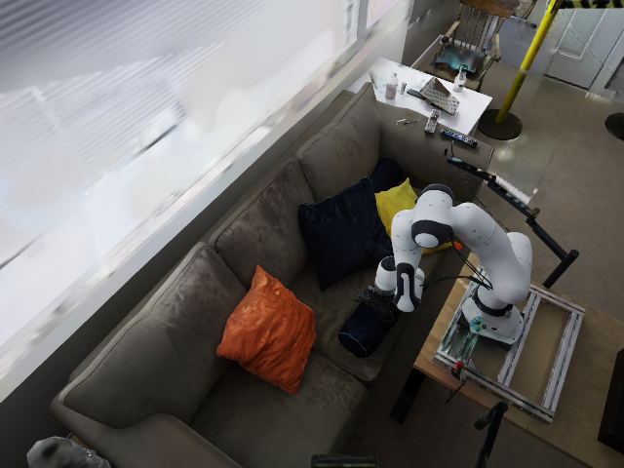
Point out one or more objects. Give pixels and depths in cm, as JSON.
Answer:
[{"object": "orange pillow", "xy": [270, 312], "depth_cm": 176.1}, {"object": "dark blue square pillow", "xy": [360, 237], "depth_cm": 202.4}, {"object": "long black remote control", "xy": [474, 145], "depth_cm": 229.7}]

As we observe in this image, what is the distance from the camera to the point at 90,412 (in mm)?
1410

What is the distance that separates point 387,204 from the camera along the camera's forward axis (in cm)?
219.6

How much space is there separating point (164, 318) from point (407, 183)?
54.95 inches

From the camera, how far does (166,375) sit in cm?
153.4

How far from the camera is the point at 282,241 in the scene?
1.948m

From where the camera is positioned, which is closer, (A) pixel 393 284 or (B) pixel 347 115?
(A) pixel 393 284

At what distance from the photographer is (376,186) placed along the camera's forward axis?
7.513 feet

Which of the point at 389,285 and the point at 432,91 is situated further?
the point at 432,91

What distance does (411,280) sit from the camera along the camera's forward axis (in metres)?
1.488

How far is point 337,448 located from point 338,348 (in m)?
0.397

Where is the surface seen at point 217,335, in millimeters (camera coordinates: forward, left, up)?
(1700, 368, -399)

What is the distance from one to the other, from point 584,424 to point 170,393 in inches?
56.58

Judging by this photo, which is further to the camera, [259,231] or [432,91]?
[432,91]

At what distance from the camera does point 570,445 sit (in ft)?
4.729

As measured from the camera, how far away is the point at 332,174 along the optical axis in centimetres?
214.6

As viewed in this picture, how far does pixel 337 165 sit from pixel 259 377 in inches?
41.75

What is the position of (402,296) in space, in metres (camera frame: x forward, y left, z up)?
(1.557, -0.323, -0.226)
